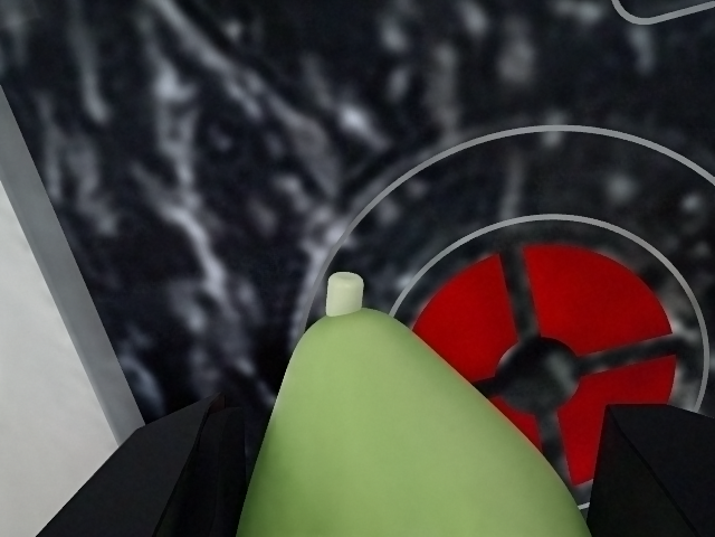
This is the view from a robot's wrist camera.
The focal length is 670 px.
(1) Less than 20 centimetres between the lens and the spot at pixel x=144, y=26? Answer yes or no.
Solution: Yes.
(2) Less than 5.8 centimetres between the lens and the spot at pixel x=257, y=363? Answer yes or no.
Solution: No.
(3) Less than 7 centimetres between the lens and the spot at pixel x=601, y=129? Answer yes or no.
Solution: No.
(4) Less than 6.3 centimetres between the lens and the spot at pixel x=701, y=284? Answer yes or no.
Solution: No.
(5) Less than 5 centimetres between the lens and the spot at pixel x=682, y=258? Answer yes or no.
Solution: No.
